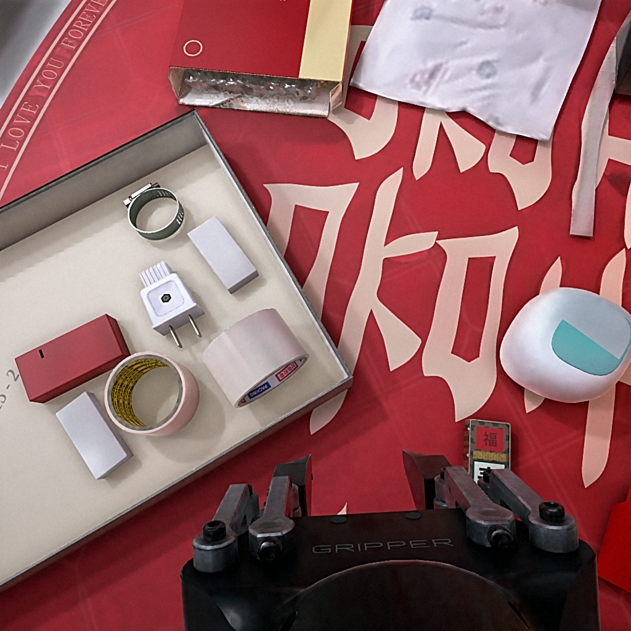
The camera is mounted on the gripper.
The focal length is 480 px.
- nearer of the large white tape roll located at (x=252, y=365) and the small red block located at (x=98, y=354): large white tape roll
- excess range of the white power plug located at (x=156, y=294) relative to the white rounded container located at (x=593, y=346) (metres): 0.049
- the white block located at (x=103, y=436) camera range (metres): 0.294
- straight-line distance the small red block located at (x=98, y=354) to the large white tape roll located at (x=252, y=365) (metres): 0.112
